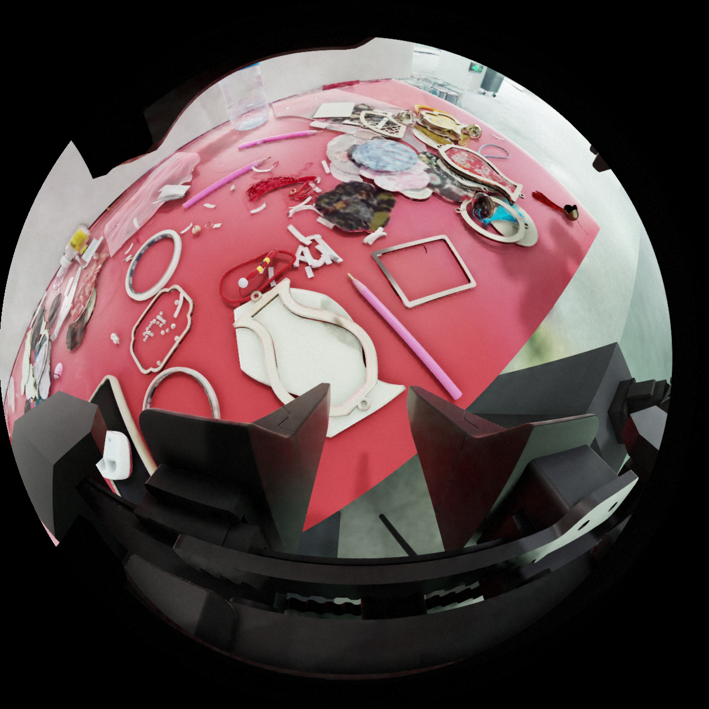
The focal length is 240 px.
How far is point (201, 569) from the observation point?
0.025m

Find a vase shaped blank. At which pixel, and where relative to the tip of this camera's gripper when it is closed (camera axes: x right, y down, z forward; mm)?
[303, 364], offset (-44, -11, 67)

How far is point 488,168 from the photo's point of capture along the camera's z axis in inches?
8.74

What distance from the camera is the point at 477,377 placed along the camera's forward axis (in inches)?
7.25

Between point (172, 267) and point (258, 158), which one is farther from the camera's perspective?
point (258, 158)

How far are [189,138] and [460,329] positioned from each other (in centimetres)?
54.1

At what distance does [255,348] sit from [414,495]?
35.22 inches

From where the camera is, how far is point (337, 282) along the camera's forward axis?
7.79 inches

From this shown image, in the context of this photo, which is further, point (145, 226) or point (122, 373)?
point (145, 226)

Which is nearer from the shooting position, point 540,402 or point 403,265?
point 403,265

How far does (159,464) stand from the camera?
40 mm

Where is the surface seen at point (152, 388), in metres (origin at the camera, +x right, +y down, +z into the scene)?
(-0.186, 0.031, 0.170)

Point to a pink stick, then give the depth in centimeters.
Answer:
(227,178), 22.0 centimeters

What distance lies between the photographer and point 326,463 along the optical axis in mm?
169

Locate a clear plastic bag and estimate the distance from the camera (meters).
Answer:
(123,222), 0.215 meters

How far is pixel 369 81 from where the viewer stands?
0.310 m

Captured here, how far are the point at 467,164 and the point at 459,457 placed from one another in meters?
0.331

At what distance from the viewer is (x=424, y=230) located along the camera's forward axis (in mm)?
212

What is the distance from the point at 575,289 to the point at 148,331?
1.823m

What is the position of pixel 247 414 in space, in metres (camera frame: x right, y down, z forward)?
(-0.083, 0.047, 0.175)
